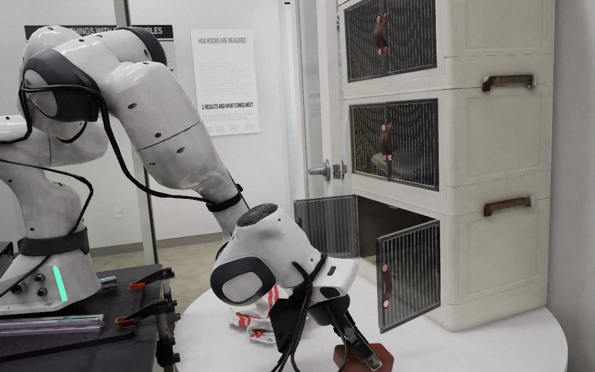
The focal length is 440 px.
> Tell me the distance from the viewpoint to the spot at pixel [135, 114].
60.3cm
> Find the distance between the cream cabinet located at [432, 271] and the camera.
97.1cm
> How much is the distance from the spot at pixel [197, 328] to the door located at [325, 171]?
87.5cm
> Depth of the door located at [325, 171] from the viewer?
174.9cm
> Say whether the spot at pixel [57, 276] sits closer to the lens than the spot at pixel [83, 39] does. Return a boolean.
false
